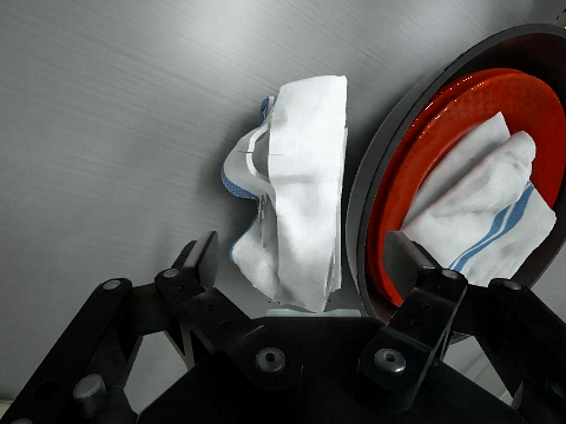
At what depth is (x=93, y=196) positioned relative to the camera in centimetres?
19.5

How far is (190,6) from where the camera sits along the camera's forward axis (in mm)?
181

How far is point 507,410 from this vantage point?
0.064m

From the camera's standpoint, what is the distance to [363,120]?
25.6 centimetres

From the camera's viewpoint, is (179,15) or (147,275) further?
(147,275)

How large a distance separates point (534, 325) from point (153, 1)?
0.234 meters

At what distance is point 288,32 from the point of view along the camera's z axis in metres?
0.208

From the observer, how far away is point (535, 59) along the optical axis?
26.9cm

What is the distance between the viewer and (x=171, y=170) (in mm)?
209

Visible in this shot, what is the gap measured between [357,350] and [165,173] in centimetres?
17.8

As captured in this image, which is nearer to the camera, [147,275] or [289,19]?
[289,19]

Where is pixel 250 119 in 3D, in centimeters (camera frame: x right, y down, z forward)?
(-2.4, -6.9, 21.8)

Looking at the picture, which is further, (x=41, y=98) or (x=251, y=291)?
(x=251, y=291)

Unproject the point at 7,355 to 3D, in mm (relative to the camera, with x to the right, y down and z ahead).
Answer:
(-198, 103, 208)

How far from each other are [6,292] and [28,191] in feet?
0.242

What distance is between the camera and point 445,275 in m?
0.106

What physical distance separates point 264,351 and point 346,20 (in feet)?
0.790

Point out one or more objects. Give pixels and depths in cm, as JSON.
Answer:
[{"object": "white towel", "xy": [308, 257], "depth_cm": 18.2}]
